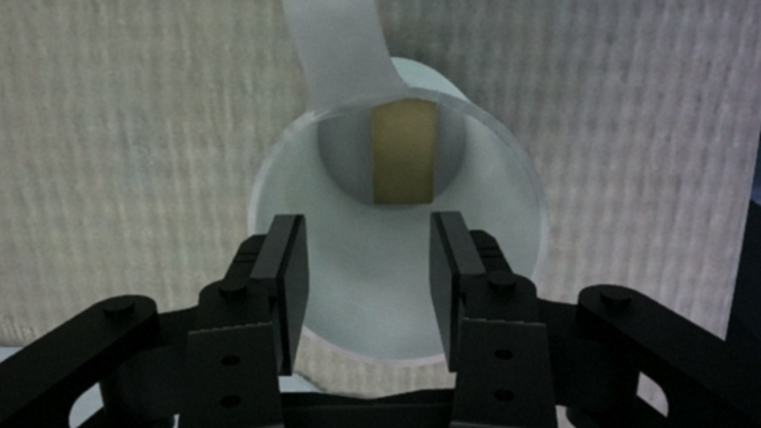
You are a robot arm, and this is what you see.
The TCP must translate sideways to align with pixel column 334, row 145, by 0.014 metres left.
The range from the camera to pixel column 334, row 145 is 0.270 metres.
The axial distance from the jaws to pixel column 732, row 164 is 0.120 metres.
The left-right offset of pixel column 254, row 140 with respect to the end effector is 0.046 metres left.
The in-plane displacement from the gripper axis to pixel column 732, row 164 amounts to 0.151 metres right and 0.013 metres down.
